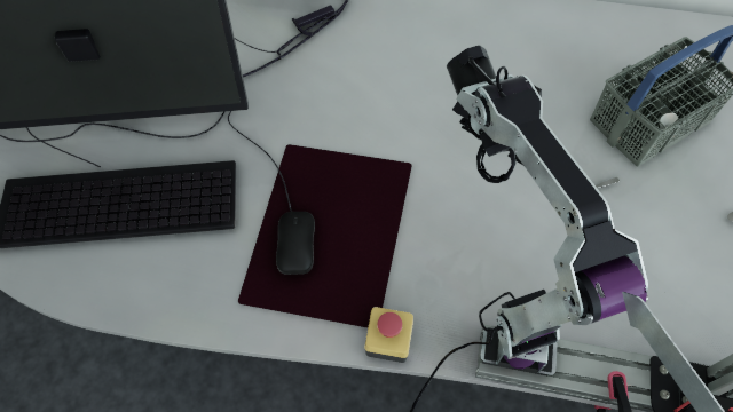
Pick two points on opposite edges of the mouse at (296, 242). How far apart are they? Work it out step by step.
True span ≈ 6.3 cm
Edges: (277, 242), (312, 243)
Apparent span = √((312 - 277)² + (243 - 242)²) = 35 px
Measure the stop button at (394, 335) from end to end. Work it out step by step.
True span ≈ 7.1 cm
Edges: (367, 331), (411, 338)
Apparent span = √((411 - 367)² + (338 - 331)²) = 45 px
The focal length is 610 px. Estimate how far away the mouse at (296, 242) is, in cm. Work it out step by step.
Distance = focal length × true span / apparent span = 610 × 6.3 / 35 = 109.8 cm
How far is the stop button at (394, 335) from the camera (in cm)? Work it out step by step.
Distance = focal length × true span / apparent span = 610 × 7.1 / 45 = 96.2 cm
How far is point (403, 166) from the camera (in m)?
1.218
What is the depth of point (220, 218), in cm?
115.1
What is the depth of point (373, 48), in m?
1.377
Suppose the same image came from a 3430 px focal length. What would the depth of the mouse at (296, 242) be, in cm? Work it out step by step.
Distance = focal length × true span / apparent span = 3430 × 6.3 / 35 = 617.4 cm
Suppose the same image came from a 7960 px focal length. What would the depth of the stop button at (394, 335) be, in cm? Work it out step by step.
Distance = focal length × true span / apparent span = 7960 × 7.1 / 45 = 1255.9 cm
